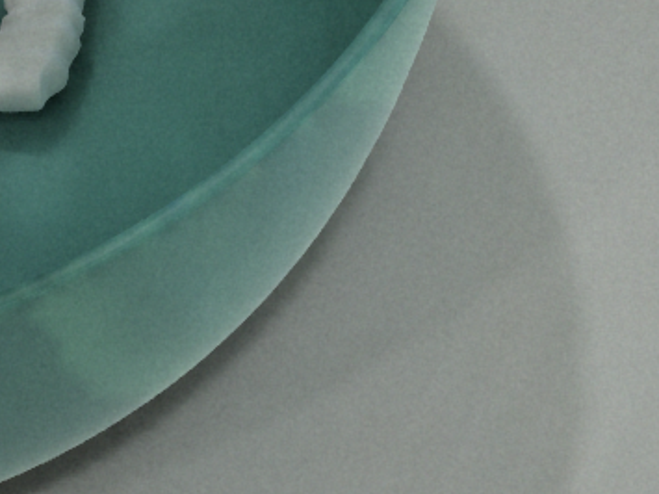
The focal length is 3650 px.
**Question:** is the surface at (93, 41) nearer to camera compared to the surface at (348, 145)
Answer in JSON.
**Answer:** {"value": false}

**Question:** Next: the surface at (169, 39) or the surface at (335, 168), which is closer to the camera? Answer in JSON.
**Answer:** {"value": "surface at (335, 168)"}

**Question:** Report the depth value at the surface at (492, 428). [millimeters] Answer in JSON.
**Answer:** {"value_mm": 421}

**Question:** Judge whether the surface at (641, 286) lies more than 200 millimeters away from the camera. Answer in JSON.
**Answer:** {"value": true}

